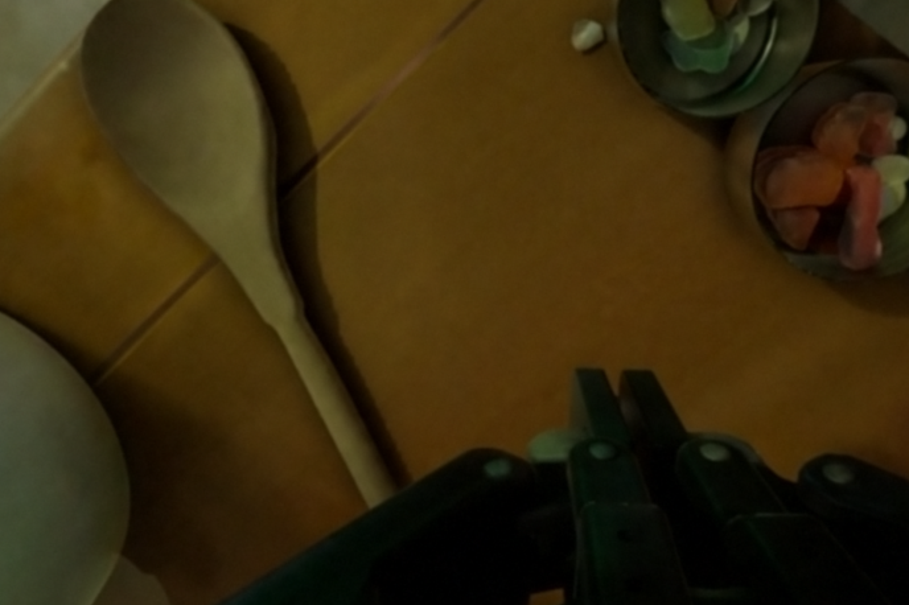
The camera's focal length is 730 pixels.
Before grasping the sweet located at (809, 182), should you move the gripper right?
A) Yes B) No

A)

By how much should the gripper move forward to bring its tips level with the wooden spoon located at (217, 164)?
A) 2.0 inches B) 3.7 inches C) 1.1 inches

B)

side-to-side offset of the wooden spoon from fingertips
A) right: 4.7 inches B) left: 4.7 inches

B)

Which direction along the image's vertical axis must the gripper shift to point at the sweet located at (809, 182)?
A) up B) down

A)

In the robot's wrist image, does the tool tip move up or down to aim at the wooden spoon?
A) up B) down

A)

